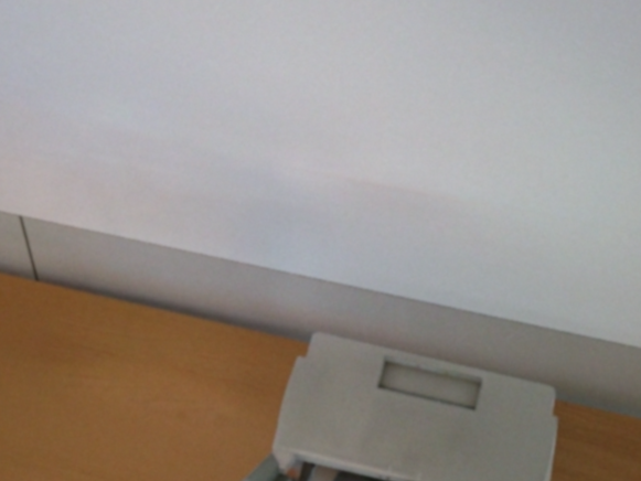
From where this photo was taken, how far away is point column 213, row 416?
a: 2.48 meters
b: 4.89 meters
b
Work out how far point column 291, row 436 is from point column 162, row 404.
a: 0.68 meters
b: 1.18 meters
a
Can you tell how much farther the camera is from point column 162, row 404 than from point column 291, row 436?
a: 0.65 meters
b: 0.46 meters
a
